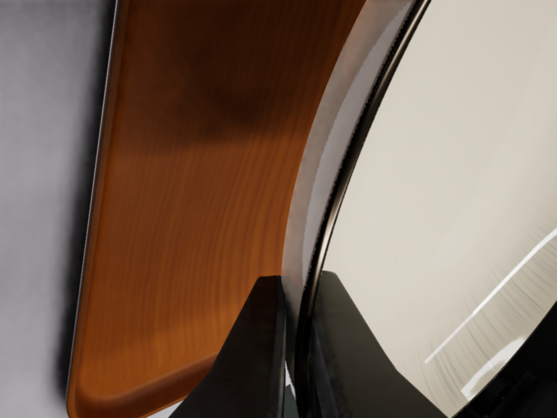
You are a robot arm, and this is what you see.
spatial distance point [487, 286] to point [104, 20] (cm): 16
farther from viewpoint point [55, 384] vs point [104, 20]: point [55, 384]
extra camera distance point [522, 288] compared to point [433, 227] (cm): 4
3D distance between point [231, 102] and point [55, 384] (cm): 13
farther item, point [231, 102] vs point [318, 97]: point [318, 97]
viewer distance to point [487, 286] (cm): 20
